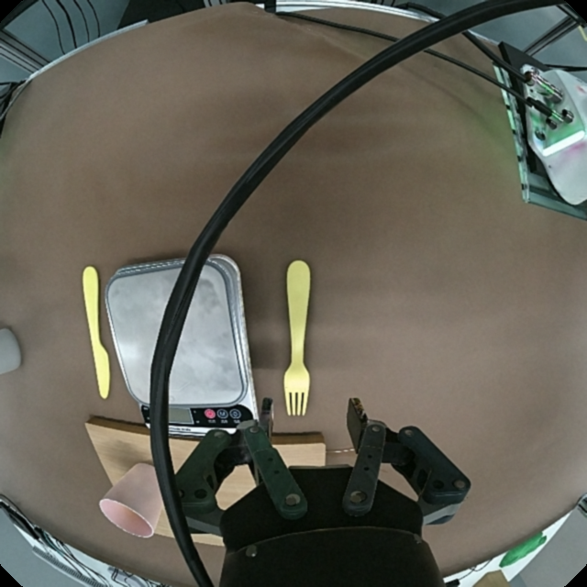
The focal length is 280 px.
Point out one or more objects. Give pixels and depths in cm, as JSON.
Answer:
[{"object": "pink cup", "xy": [126, 511], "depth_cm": 23.6}, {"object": "yellow knife", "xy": [92, 310], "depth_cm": 26.7}, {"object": "yellow fork", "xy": [292, 383], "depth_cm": 28.1}]

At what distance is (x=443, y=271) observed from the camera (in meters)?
0.267

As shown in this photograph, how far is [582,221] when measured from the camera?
0.254 metres

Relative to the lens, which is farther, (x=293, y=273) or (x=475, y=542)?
(x=475, y=542)

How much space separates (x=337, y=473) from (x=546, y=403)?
46.1cm

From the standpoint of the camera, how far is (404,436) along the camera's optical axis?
129 mm

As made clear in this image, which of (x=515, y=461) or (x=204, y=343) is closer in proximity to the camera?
(x=204, y=343)

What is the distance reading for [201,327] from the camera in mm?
243

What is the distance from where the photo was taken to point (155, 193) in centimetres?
25.5

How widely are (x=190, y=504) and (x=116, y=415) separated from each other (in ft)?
0.989

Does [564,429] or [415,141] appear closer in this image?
[415,141]

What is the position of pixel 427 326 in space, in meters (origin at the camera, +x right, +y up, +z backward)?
(0.147, -0.036, -0.276)

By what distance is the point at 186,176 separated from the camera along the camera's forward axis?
0.253m

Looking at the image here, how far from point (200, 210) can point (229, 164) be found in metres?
0.055

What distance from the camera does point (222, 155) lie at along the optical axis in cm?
25.0

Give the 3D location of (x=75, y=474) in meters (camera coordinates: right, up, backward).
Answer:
(-0.411, -0.342, -0.321)

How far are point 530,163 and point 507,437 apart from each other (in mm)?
411

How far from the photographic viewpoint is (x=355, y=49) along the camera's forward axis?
0.225 metres
